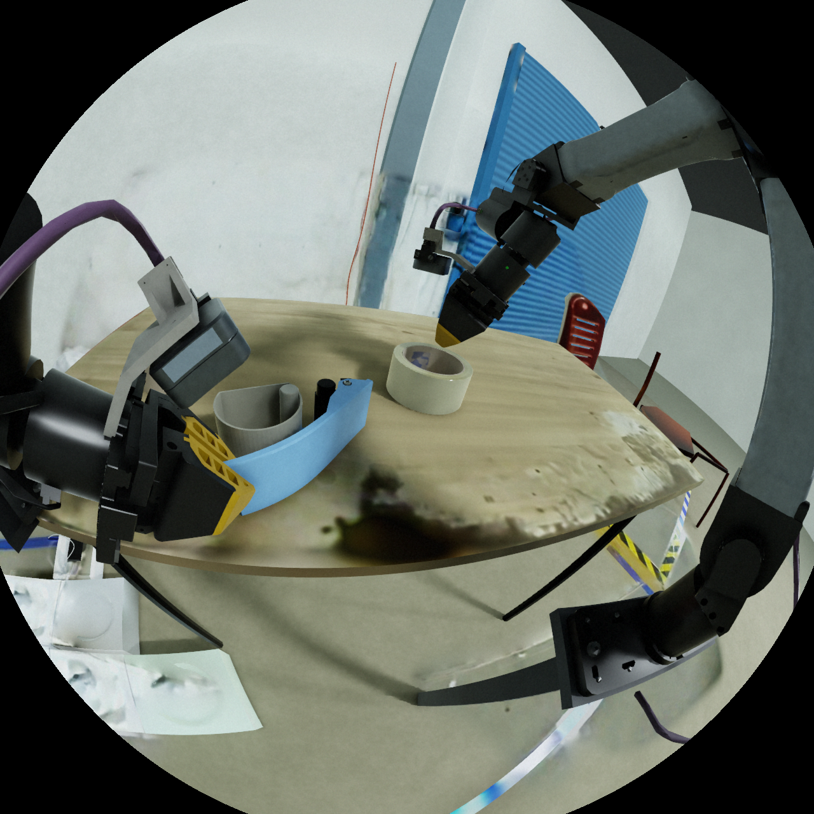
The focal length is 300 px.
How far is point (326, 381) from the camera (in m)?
0.260
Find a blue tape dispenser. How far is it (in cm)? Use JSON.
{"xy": [276, 444], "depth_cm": 18.3}
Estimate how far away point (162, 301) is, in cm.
10.4
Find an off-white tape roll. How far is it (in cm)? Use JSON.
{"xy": [420, 384], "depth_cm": 33.3}
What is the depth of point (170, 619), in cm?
52.3
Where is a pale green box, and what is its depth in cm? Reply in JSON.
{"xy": [207, 682], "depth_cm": 39.0}
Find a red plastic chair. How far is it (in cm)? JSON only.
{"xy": [582, 309], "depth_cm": 132.4}
